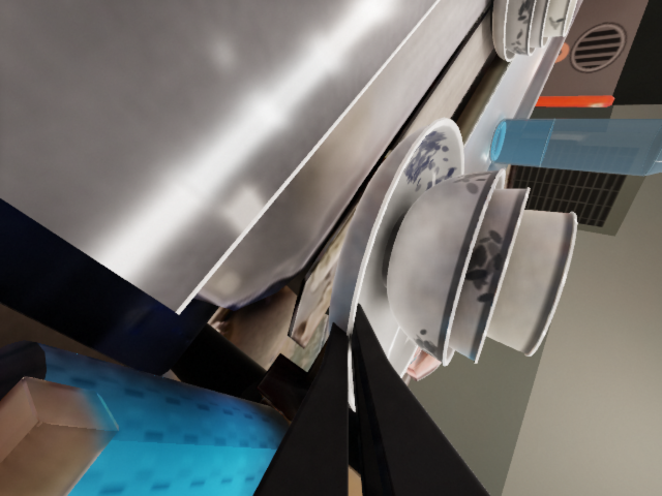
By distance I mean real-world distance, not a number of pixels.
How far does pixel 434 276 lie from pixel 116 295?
1.088 ft

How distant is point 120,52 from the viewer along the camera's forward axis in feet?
0.208

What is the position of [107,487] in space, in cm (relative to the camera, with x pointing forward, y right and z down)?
(10.8, -8.6, 9.2)

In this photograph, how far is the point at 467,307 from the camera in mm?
118

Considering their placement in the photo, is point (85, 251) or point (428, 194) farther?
point (428, 194)

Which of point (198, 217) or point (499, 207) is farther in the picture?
point (499, 207)

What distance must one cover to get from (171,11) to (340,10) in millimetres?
74

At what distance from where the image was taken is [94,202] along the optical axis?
2.69 inches

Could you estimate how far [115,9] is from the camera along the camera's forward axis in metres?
0.060

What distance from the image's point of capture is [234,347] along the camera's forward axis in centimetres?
44.6

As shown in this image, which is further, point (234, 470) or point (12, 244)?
point (12, 244)

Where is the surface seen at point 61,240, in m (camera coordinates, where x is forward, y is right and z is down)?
(0.254, -0.245, -0.007)

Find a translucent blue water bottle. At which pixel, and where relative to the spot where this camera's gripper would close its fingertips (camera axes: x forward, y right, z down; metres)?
(511, 138), offset (0.311, 0.268, -0.194)

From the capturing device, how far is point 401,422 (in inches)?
2.41

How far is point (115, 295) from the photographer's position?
0.981 feet

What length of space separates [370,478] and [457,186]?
0.387ft

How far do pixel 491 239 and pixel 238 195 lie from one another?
0.333ft

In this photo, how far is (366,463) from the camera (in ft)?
0.289
